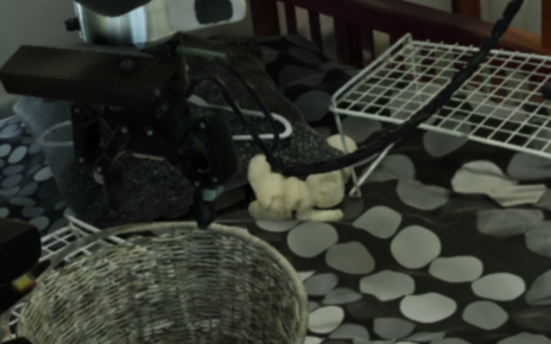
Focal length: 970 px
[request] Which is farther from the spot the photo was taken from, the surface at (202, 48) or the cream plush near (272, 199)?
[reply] the surface at (202, 48)
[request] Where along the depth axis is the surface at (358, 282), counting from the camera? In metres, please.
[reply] approx. 1.39 m
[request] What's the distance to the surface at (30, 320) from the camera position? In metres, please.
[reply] approx. 0.94 m
